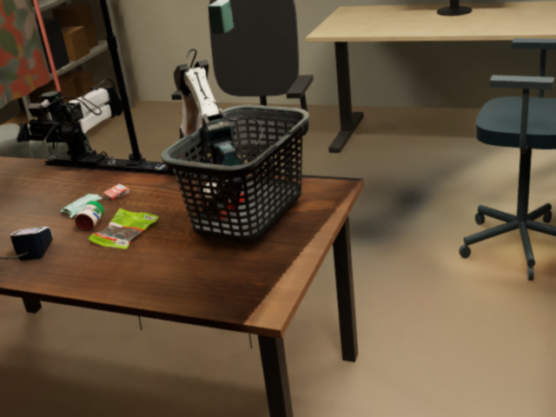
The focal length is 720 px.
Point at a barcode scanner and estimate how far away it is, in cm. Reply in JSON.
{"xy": [35, 238], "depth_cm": 208.1}
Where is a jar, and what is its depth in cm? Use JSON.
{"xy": [95, 215], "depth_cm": 223.0}
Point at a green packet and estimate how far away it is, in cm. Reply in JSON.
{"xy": [124, 234], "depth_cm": 216.5}
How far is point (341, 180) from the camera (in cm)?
236.3
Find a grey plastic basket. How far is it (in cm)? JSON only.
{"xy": [233, 228], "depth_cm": 200.8}
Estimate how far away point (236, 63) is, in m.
3.697
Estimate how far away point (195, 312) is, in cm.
179.7
